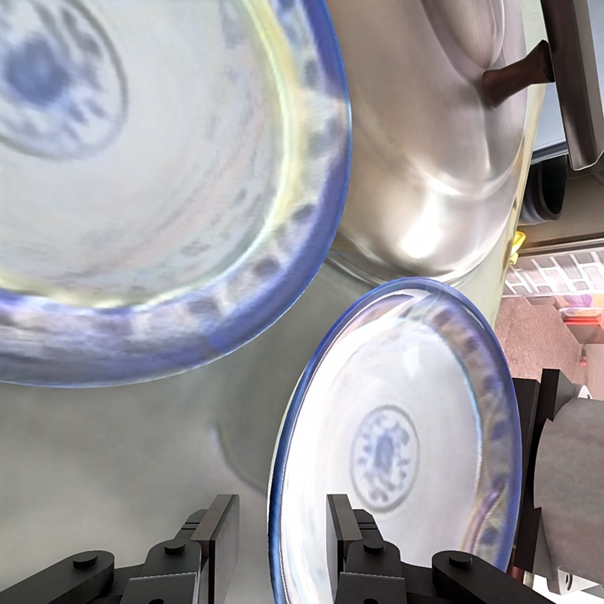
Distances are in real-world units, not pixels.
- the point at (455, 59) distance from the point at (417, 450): 8.6 inches
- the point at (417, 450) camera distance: 9.6 inches
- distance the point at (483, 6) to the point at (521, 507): 14.5 inches
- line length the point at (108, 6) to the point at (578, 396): 18.2 inches
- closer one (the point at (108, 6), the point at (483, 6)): the point at (108, 6)
